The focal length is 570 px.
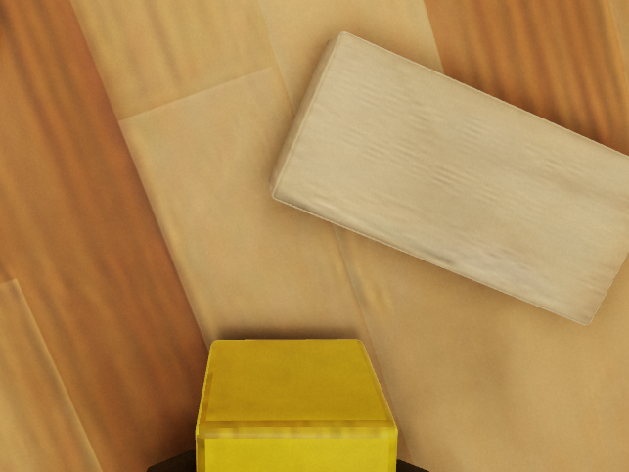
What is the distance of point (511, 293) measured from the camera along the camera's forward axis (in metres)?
0.101

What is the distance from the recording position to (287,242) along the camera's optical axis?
0.363ft

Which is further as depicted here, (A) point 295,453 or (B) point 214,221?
(B) point 214,221

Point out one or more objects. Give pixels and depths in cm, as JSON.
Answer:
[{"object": "rectangular wooden block", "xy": [534, 193], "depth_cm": 9.7}]

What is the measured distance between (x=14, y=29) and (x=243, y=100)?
43 mm

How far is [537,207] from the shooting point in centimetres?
9.8

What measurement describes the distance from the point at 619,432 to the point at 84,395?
111mm

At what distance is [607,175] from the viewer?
0.098 metres

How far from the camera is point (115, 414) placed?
11.6 centimetres

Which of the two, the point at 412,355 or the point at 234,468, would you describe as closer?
the point at 234,468

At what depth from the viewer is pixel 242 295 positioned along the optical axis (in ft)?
0.369

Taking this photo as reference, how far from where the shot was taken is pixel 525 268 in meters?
0.101

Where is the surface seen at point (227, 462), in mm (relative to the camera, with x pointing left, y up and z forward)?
(12, -32, 82)

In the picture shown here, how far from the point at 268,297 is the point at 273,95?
0.039 meters

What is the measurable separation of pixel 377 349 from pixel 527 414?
3.5 cm

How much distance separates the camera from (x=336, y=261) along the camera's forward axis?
0.370 ft

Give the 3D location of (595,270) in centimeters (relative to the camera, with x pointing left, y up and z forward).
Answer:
(-4.7, -0.5, 10.2)
